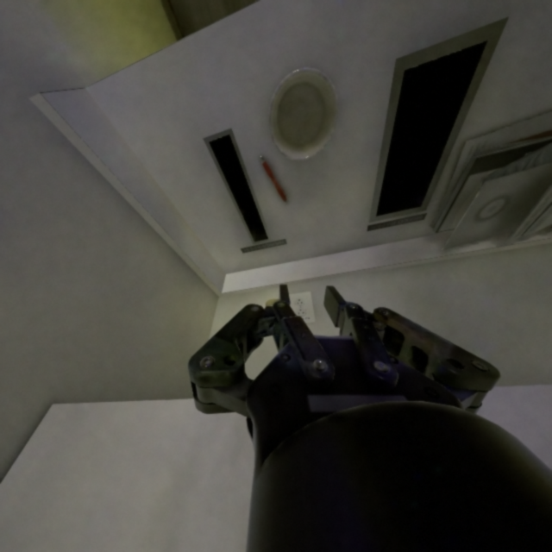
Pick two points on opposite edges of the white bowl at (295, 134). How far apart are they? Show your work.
Physical size ≈ 12.8 cm
Edge pixels: (268, 113), (337, 113)
Apparent size = 337 - 268 = 69 px
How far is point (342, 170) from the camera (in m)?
0.449
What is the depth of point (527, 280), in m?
0.466
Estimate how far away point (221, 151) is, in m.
0.464
